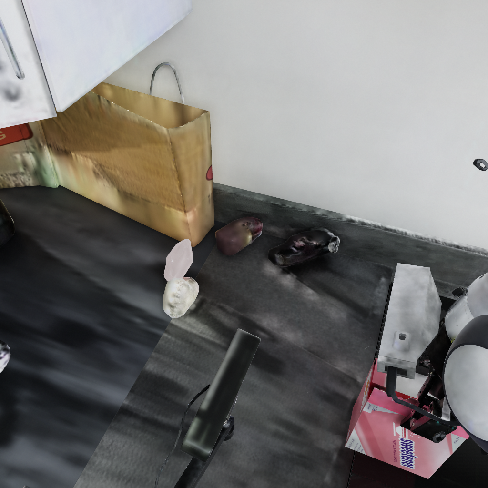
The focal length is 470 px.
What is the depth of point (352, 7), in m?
0.71
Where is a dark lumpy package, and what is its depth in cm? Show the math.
Pixel: (327, 243)
Endpoints: (267, 257), (337, 236)
Span in pixels = √((337 - 267)² + (257 - 236)²) = 73 px
Actual span ≈ 15.6 cm
Depth = focal length × actual span / span in pixels = 470 × 15.6 / 73 = 100.4 cm
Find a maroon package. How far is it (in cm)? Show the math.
Pixel: (234, 240)
Endpoints: (217, 247), (260, 220)
Span in pixels = √((260 - 217)² + (247 - 220)²) = 51 px
Actual span ≈ 11.2 cm
Depth = focal length × actual span / span in pixels = 470 × 11.2 / 51 = 103.2 cm
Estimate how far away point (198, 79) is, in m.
0.90
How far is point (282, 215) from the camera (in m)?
1.02
